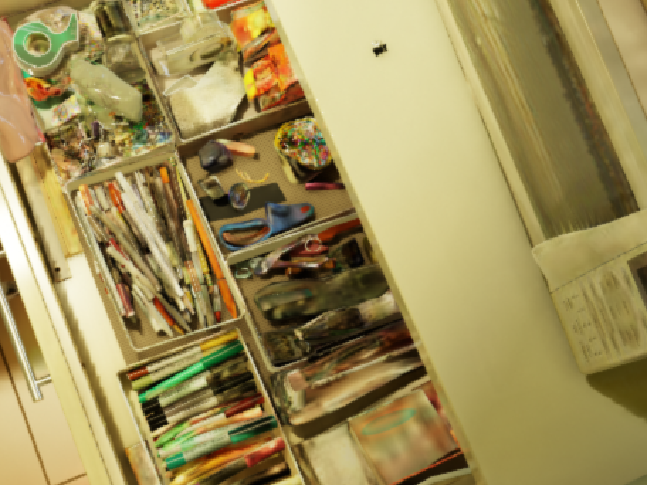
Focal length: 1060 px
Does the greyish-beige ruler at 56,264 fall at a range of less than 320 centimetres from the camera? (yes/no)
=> Yes
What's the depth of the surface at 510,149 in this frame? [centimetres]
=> I'd say 113 centimetres.
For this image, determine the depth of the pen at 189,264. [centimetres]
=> Close to 128 centimetres.
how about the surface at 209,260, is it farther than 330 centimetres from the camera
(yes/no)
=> No
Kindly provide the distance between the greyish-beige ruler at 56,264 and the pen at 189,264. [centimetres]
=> They're about 16 centimetres apart.
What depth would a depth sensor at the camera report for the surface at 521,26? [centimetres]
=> The surface at 521,26 sits about 101 centimetres away.
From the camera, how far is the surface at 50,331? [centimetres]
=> Approximately 113 centimetres.
